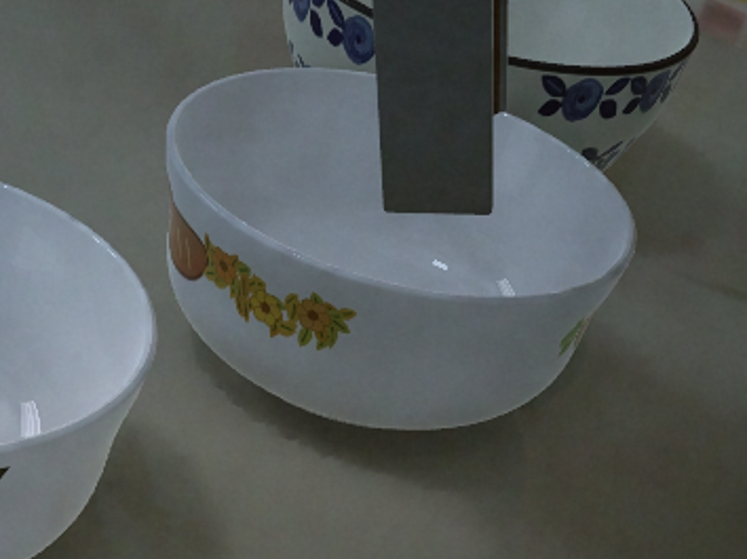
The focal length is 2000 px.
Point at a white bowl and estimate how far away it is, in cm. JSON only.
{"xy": [250, 271], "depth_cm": 54.9}
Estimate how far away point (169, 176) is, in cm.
57.5
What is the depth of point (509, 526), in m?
0.570
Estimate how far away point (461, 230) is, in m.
0.657
